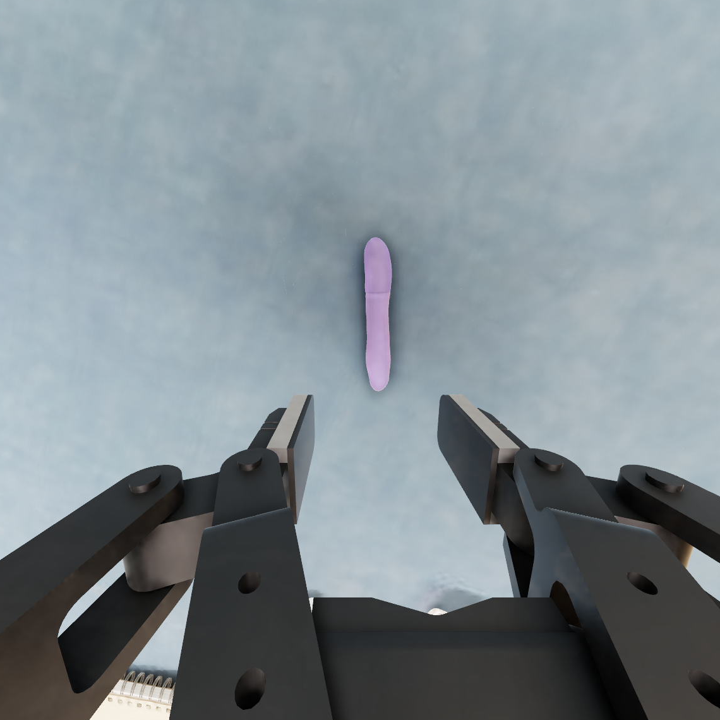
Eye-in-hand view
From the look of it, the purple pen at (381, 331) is 16.9cm from the camera.
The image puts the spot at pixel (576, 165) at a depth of 15.9cm.
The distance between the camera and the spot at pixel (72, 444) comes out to 19.9cm.
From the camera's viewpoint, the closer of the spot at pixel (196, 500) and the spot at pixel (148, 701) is the spot at pixel (196, 500).
